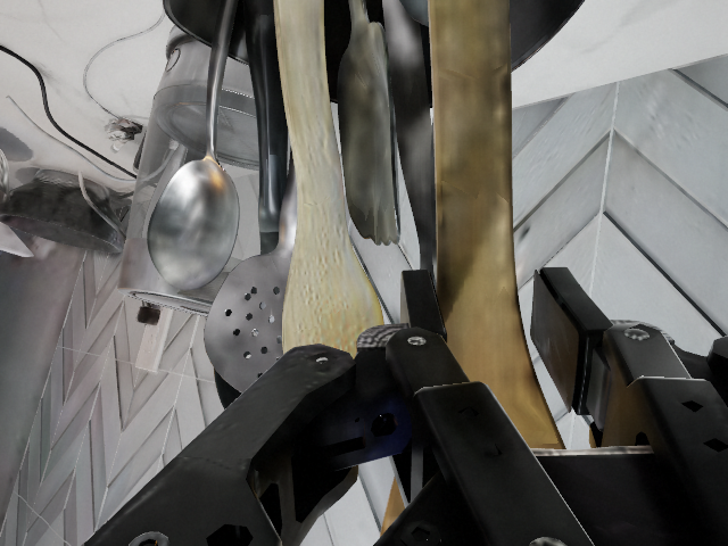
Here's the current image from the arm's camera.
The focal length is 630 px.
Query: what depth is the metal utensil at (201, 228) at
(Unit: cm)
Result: 34.7 cm.
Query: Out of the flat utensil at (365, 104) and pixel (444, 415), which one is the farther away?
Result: The flat utensil at (365, 104).
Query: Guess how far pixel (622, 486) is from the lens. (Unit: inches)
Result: 3.4 in.
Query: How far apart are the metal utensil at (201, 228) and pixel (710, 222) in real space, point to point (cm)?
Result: 32.7 cm.
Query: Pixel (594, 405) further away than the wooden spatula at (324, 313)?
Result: No.
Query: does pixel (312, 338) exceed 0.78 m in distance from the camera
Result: No.
